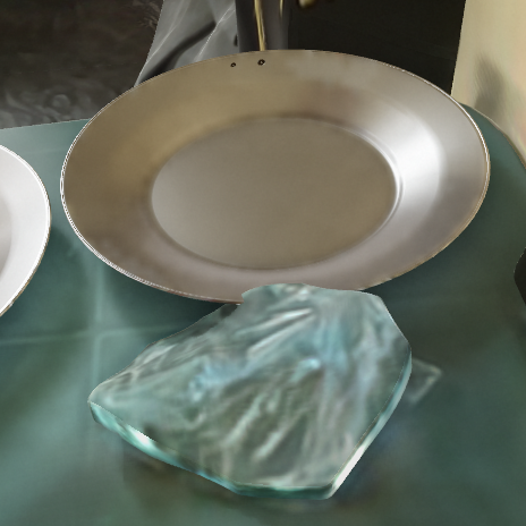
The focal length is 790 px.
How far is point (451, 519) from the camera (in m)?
0.28
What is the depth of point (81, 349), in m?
0.36
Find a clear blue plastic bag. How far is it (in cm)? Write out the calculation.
Pixel: (245, 401)
Edge pixels: (209, 479), (294, 283)
Size in pixels = sqrt((294 - 209)**2 + (479 - 283)**2) = 214 px
Physical size ~ 9.0 cm
Depth = focal length * physical size / size in pixels = 790 * 9.0 / 214 = 33.2 cm
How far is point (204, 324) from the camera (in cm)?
34.7
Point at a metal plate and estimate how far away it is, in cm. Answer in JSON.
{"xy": [308, 127], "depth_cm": 45.6}
